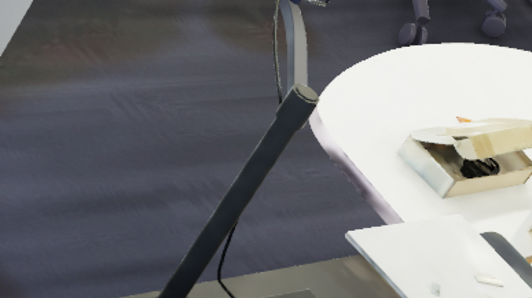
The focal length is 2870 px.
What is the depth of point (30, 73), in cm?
594.1
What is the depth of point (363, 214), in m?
6.26
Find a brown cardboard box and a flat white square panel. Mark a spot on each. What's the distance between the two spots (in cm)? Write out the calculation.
Brown cardboard box: at (487, 158), depth ≈ 496.0 cm
Flat white square panel: at (426, 256), depth ≈ 427.8 cm
Gap across the image ≈ 20.1 cm
Depth gap = 496.0 - 427.8 = 68.2 cm
Distance = √(gap across the image² + depth gap²) = √(20.1² + 68.2²) = 71.1 cm
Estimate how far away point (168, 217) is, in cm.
580.1
